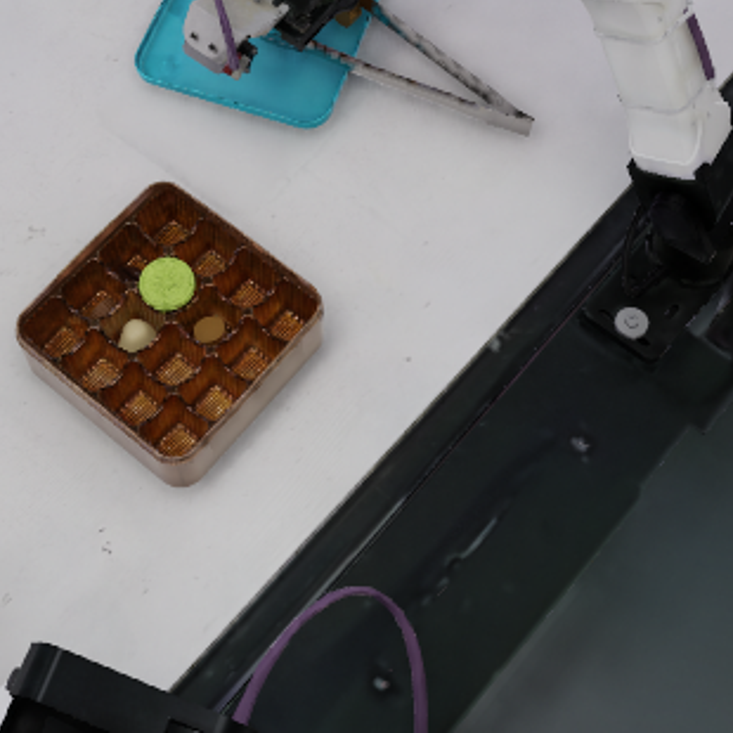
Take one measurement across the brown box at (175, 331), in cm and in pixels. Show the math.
Physical size ≈ 19.8 cm
Endpoints: (83, 248), (263, 411)
Apparent size = √((263 - 83)² + (411 - 248)²) = 243 px
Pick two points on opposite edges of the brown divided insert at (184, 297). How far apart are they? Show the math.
Physical size ≈ 17.7 cm
Endpoints: (94, 399), (240, 236)
Apparent size = √((240 - 94)² + (399 - 236)²) = 219 px
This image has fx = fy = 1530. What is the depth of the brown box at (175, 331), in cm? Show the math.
Distance = focal length × physical size / apparent size = 1530 × 19.8 / 243 = 124.7 cm
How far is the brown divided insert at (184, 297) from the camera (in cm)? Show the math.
Distance = focal length × physical size / apparent size = 1530 × 17.7 / 219 = 123.7 cm
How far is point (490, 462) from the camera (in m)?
1.181
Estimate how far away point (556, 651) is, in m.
1.111
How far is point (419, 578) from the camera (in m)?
1.142
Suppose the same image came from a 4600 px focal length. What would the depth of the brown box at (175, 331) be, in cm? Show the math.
Distance = focal length × physical size / apparent size = 4600 × 19.8 / 243 = 374.8 cm
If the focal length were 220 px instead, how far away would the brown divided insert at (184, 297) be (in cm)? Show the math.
Distance = focal length × physical size / apparent size = 220 × 17.7 / 219 = 17.8 cm
